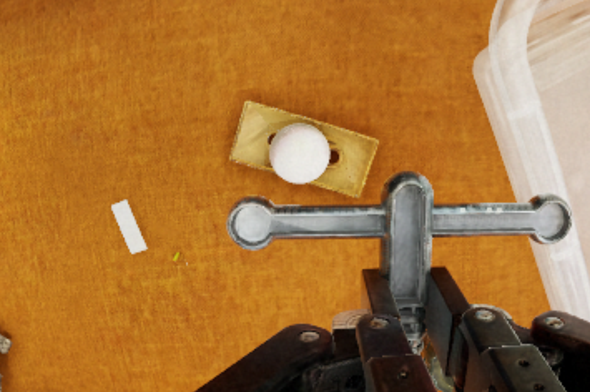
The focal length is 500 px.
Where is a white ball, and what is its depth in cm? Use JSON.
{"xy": [298, 161], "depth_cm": 28.6}
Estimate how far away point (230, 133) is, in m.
0.321
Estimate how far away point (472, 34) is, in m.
0.309
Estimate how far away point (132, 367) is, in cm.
35.8
